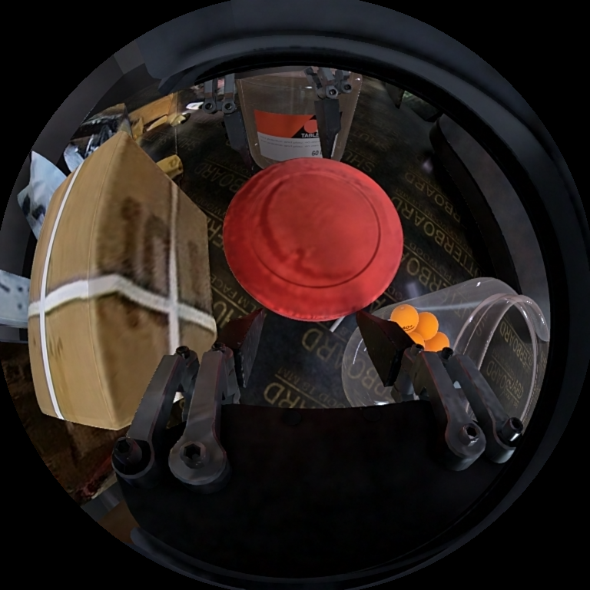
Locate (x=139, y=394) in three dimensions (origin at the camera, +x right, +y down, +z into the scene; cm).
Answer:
(-10.6, 6.8, 10.2)

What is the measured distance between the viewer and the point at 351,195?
13.5cm

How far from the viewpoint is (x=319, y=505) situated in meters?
0.022

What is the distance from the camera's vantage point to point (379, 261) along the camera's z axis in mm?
126

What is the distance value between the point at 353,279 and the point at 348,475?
0.357 ft

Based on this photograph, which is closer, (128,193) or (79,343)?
(79,343)

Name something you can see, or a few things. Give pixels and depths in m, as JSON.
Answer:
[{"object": "red jar lid", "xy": [341, 261], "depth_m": 0.127}, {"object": "strapped brown parcel", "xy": [111, 228], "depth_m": 0.103}]

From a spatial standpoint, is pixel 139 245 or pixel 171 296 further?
pixel 171 296

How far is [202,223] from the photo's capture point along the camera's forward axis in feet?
0.941

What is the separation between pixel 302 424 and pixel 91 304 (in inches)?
5.12

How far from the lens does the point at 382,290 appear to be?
12.3cm

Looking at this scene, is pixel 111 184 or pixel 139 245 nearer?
pixel 111 184

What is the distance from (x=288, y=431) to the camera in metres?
0.039

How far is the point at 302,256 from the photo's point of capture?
5.05 inches

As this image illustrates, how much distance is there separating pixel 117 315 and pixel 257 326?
0.098m

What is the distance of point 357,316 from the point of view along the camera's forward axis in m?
0.130

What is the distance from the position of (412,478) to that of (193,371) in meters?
0.070

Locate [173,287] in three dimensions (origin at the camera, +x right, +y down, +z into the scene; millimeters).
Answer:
(-124, -7, 187)
